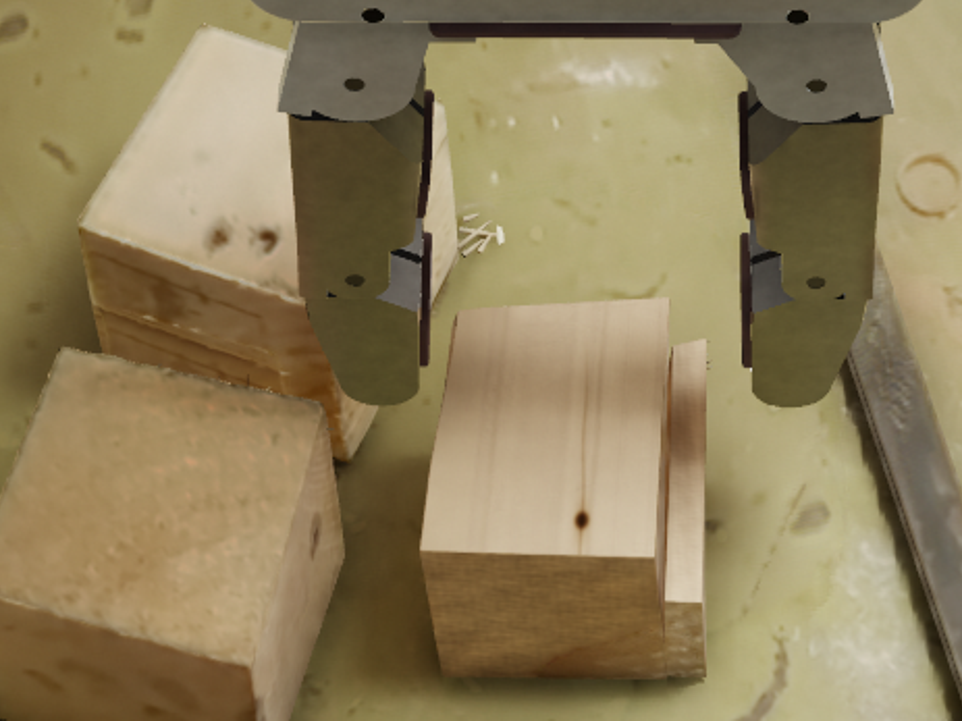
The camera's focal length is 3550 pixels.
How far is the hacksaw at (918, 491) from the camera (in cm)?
104.4
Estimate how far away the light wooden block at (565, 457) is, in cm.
100.1
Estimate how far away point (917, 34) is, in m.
1.112
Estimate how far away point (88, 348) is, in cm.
105.2
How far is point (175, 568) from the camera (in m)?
0.926
